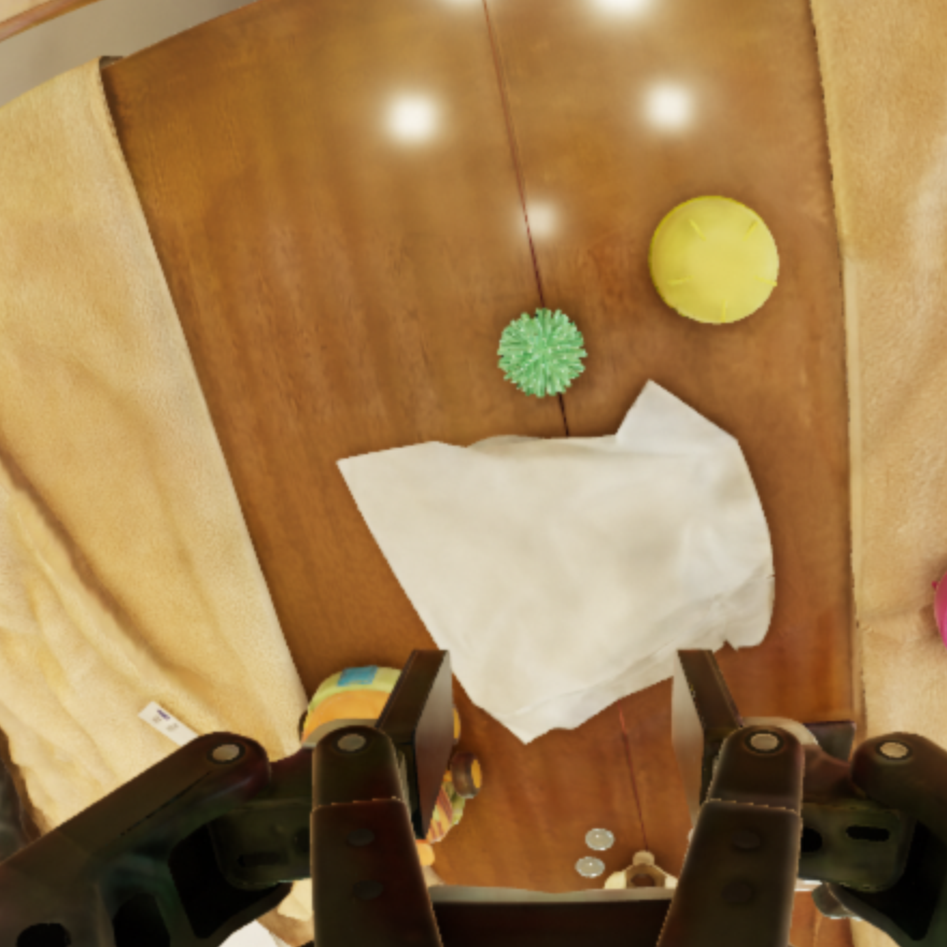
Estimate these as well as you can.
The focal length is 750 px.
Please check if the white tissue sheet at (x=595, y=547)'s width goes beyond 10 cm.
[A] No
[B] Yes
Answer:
[B]
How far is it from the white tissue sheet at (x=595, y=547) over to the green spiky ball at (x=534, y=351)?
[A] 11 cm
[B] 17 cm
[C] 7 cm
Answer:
[A]
